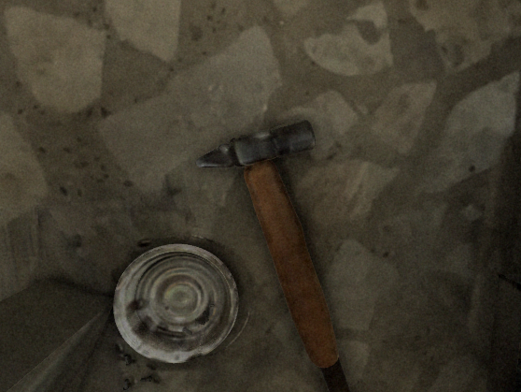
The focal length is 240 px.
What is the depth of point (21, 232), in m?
0.25
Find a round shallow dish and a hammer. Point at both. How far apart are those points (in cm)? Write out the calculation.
Round shallow dish: at (161, 291), depth: about 26.3 cm
Hammer: at (305, 312), depth: about 24.2 cm
Difference in the image plane: about 15.4 cm
Depth difference = 26.3 - 24.2 = 2.1 cm
Total distance = sqrt(difference in the image plane^2 + depth difference^2) = sqrt(15.4^2 + 2.1^2) = 15.5 cm
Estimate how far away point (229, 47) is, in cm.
25.8
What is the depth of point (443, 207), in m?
0.29
